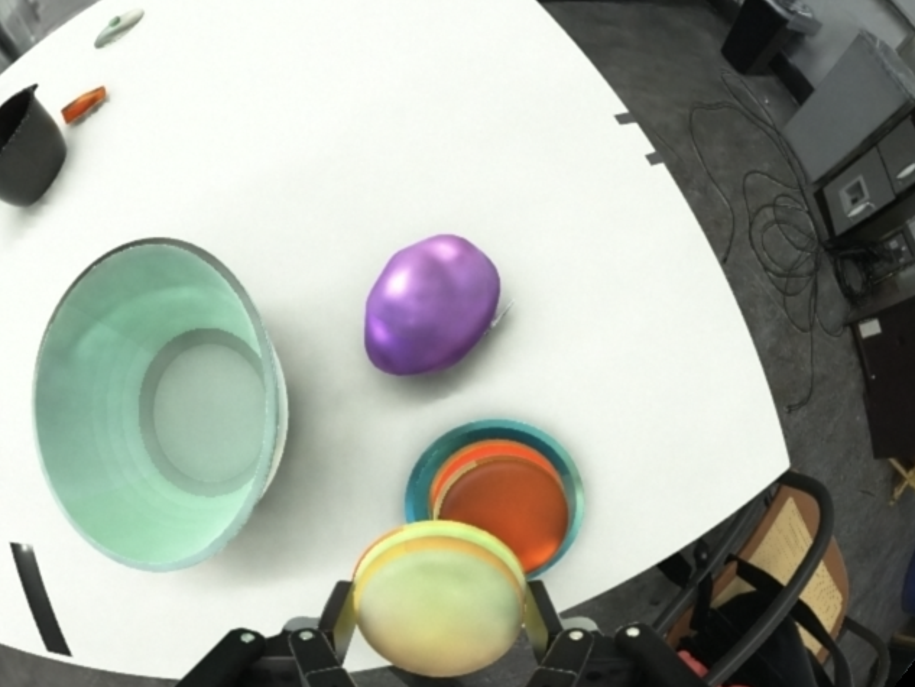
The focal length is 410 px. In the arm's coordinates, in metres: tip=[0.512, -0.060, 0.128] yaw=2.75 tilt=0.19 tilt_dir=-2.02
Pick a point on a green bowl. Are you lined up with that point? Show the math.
Green bowl: pixel (203, 430)
Going straight down, the gripper lands at: (438, 561)
Gap right in the picture ~ -0.147 m
Gap up in the picture ~ 0.063 m
Picture right, in the arm's axes = (cos(yaw), sin(yaw)) = (cos(2.75), sin(2.75)) = (-0.924, 0.382)
Picture up, in the arm's axes = (-sin(yaw), cos(yaw)) = (-0.382, -0.924)
Move = gap right * picture right + gap up * picture up = -0.147 * (-0.924, 0.382) + 0.063 * (-0.382, -0.924) = (0.112, -0.114) m
Target = tip + move = (0.512, -0.060) + (0.112, -0.114) = (0.624, -0.174) m
Distance to move = sqrt(0.112**2 + (-0.114)**2) = 0.160 m
Lined up (within 0.02 m)? 0.160 >= 0.02, so no
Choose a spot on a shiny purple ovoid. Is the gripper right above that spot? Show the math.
Shiny purple ovoid: pixel (417, 297)
Going straight down, the gripper lands at: (438, 561)
Gap right in the picture ~ -0.010 m
Gap up in the picture ~ 0.130 m
Picture right, in the arm's axes = (cos(yaw), sin(yaw)) = (cos(2.75), sin(2.75)) = (-0.924, 0.382)
Picture up, in the arm's axes = (-sin(yaw), cos(yaw)) = (-0.382, -0.924)
Move = gap right * picture right + gap up * picture up = -0.010 * (-0.924, 0.382) + 0.130 * (-0.382, -0.924) = (-0.040, -0.124) m
Target = tip + move = (0.512, -0.060) + (-0.040, -0.124) = (0.472, -0.184) m
Distance to move = sqrt((-0.040)**2 + (-0.124)**2) = 0.130 m
Lined up (within 0.02 m)? 0.130 >= 0.02, so no
